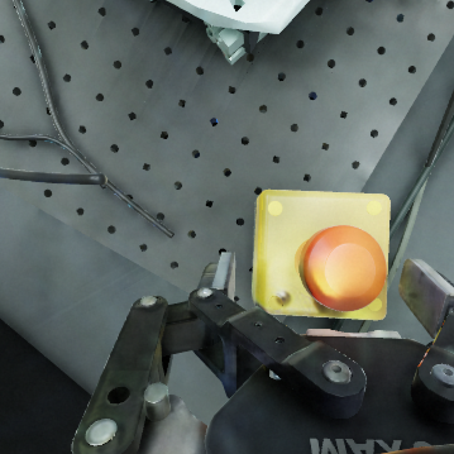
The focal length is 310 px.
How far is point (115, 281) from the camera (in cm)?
23.3
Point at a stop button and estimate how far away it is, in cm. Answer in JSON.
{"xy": [316, 254], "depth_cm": 13.6}
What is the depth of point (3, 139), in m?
0.216
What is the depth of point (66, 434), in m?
0.198
